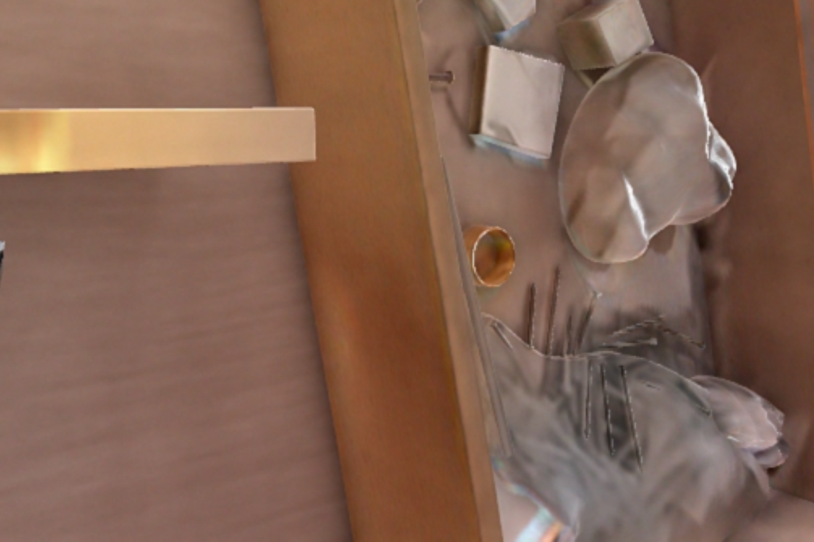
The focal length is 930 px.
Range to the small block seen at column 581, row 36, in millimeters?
Close to 456 millimeters.

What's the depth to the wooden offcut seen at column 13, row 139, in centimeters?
22.3 centimeters or so.

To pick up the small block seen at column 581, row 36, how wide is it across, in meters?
Roughly 0.042 meters.

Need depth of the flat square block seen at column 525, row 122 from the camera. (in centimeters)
The flat square block seen at column 525, row 122 sits about 44.4 centimeters away.

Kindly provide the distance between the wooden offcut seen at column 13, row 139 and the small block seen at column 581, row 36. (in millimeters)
My estimate is 315 millimeters.

